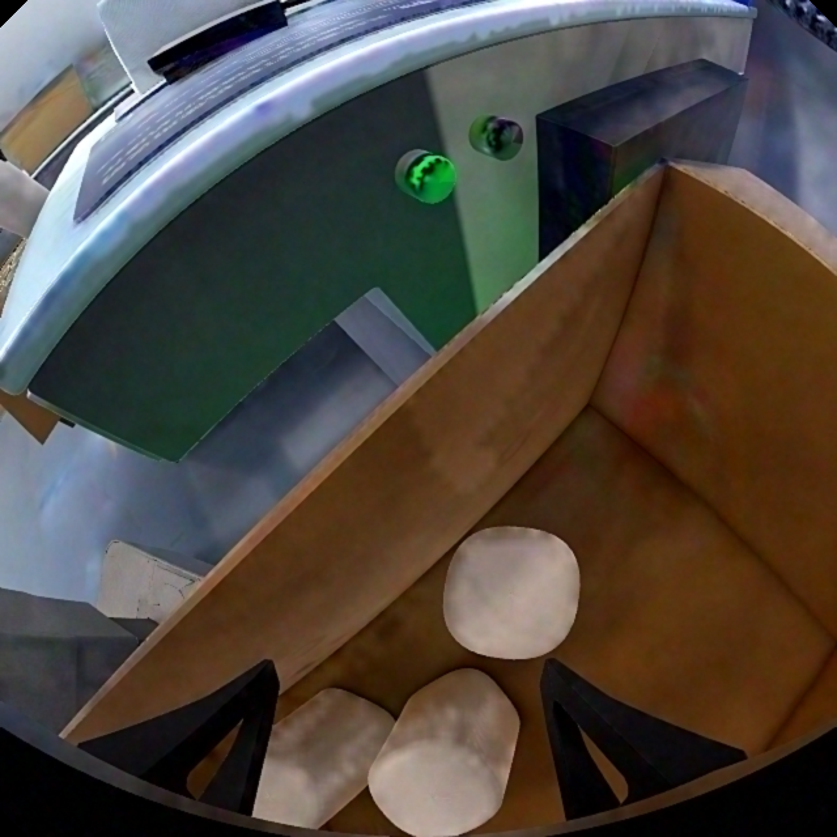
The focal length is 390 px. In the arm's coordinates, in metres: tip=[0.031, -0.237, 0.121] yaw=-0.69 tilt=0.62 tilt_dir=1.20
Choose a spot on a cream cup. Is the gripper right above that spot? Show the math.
Cream cup: at (530, 572)
Spot straight below the gripper: (455, 631)
Gap right in the picture ≈ 0.047 m
Gap up in the picture ≈ 0.036 m
Picture right, in the arm's axes = (cos(yaw), sin(yaw)) = (cos(-0.69), sin(-0.69)) = (0.771, -0.637)
Picture up, in the arm's axes = (-sin(yaw), cos(yaw)) = (0.637, 0.771)
Move = gap right * picture right + gap up * picture up = 0.047 * (0.771, -0.637) + 0.036 * (0.637, 0.771) = (0.059, -0.002) m
Target = tip + move = (0.031, -0.237) + (0.059, -0.002) = (0.090, -0.239) m
Length of the move = sqrt(0.059^2 + (-0.002)^2) = 0.059 m
Lined up (within 0.02 m)? 0.059 >= 0.02, so no
